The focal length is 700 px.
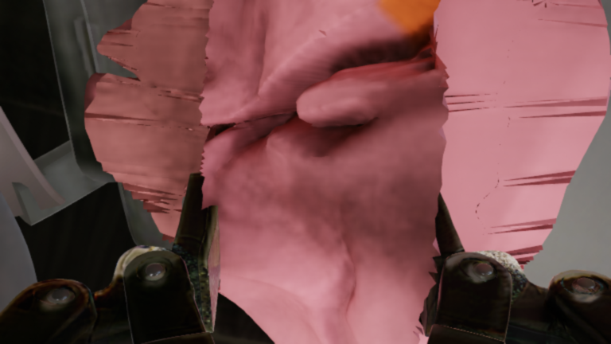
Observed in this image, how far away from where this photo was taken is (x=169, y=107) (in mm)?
197

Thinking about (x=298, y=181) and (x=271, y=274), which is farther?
(x=271, y=274)

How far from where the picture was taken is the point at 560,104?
20.2 cm

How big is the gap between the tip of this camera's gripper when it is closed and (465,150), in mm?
50

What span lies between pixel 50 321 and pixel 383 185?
0.067 m

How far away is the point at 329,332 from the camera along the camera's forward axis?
0.622 ft

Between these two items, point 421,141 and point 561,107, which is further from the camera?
point 561,107

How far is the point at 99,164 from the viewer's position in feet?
1.299

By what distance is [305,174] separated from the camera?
0.484 feet

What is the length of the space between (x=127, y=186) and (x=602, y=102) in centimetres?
14.3

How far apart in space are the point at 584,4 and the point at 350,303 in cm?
10.0

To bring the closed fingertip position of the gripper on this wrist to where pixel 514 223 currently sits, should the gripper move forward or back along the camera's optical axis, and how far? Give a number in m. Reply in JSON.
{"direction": "forward", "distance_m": 0.040}

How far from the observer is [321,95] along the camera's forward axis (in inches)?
5.60

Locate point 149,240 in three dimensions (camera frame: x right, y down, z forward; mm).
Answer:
(-80, 35, 362)

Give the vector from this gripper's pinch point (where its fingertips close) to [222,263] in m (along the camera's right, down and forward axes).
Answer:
(-0.023, 0.016, -0.011)

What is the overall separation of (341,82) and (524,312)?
57mm

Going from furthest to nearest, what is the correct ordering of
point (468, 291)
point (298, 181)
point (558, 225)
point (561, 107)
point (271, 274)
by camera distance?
point (558, 225) > point (561, 107) > point (271, 274) > point (298, 181) > point (468, 291)

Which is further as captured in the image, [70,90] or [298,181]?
[70,90]

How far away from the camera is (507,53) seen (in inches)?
7.46

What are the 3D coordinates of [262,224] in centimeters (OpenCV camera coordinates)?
(-1.0, 1.2, 16.7)

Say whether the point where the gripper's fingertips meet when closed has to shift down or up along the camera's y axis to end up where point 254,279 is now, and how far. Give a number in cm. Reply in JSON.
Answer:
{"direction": "down", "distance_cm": 2.0}

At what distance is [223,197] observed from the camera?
16.1 centimetres

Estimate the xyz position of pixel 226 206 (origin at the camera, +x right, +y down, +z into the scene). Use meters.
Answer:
(-0.018, 0.008, 0.162)

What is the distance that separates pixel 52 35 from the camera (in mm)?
354

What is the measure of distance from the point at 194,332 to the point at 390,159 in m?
0.050

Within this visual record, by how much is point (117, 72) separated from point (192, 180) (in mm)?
157

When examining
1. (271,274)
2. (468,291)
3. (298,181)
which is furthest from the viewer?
(271,274)
